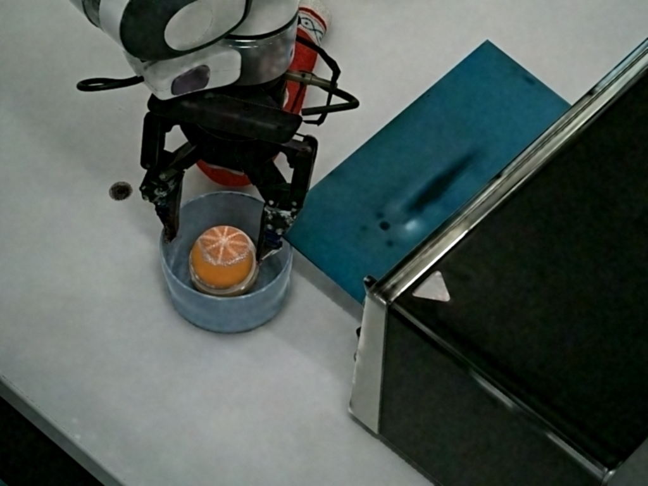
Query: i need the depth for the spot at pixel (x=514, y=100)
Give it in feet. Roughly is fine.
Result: Around 6 feet.
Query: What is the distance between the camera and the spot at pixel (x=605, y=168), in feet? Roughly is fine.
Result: Around 6 feet.
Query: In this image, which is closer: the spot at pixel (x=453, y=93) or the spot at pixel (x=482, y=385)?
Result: The spot at pixel (x=482, y=385).
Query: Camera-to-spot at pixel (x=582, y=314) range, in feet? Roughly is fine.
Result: Around 5 feet.
